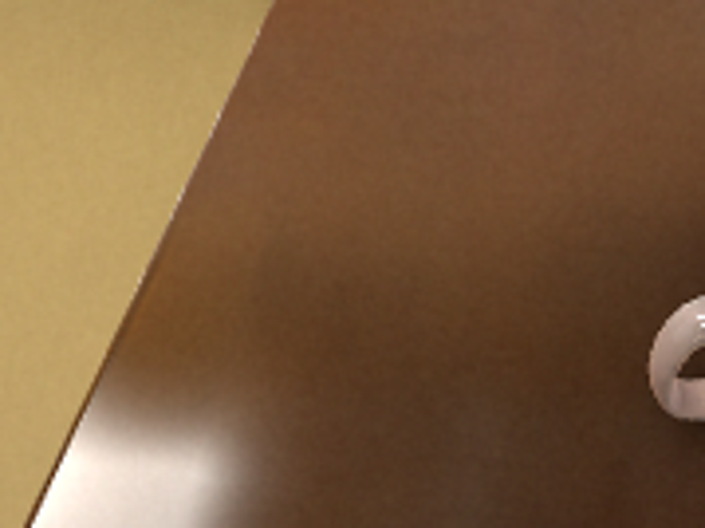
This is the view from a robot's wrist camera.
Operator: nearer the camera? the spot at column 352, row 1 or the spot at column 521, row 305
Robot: The spot at column 521, row 305 is closest.
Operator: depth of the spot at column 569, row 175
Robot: 18.9 in from the camera.
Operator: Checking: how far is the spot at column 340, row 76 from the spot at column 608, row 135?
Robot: Close to 7.1 in.
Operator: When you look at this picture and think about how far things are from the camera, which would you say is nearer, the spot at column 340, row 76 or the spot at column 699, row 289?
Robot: Closer: the spot at column 699, row 289
